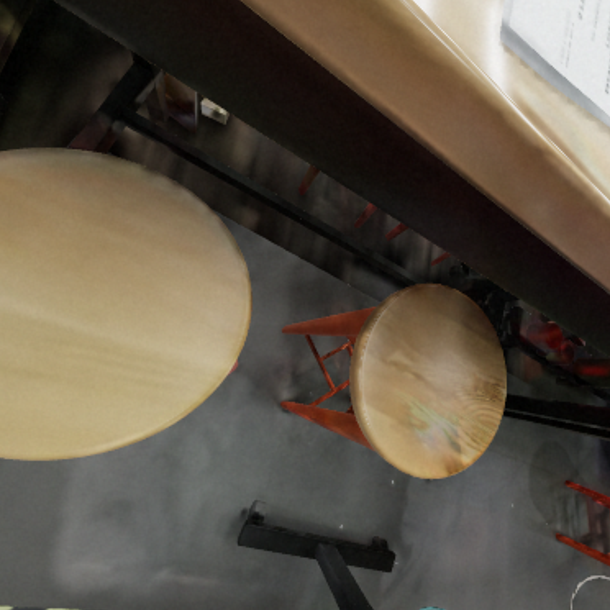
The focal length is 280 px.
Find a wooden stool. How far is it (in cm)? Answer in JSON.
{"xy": [95, 305], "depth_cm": 29.7}
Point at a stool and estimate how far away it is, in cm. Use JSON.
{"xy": [445, 407], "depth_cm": 47.6}
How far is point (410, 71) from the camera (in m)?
0.116
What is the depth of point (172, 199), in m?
0.338
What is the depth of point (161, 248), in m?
0.327
